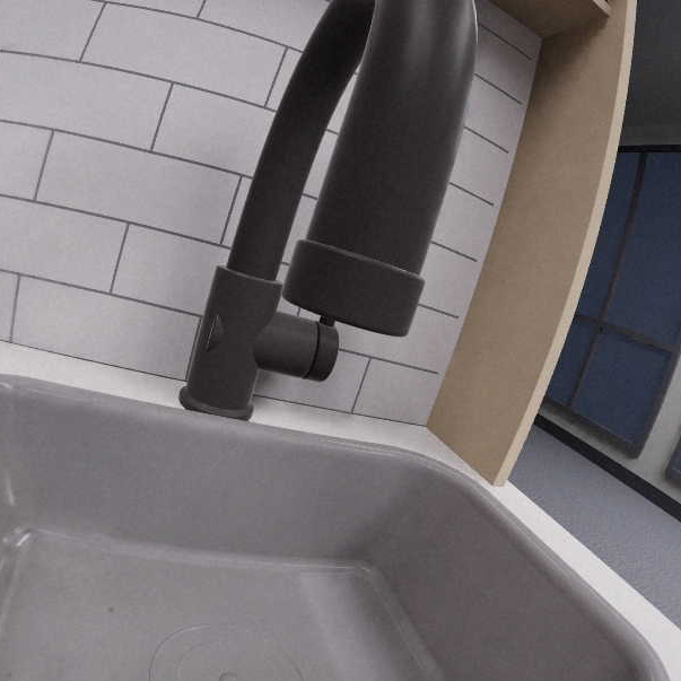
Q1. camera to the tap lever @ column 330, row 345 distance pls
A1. Approximately 20.6 centimeters

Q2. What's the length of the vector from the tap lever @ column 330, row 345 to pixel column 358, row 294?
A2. Approximately 13.2 centimeters

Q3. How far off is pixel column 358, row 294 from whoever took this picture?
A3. Approximately 7.5 centimeters

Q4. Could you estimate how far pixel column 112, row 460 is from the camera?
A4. Approximately 16.3 centimeters

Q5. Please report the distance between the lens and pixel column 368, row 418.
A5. Approximately 26.7 centimeters

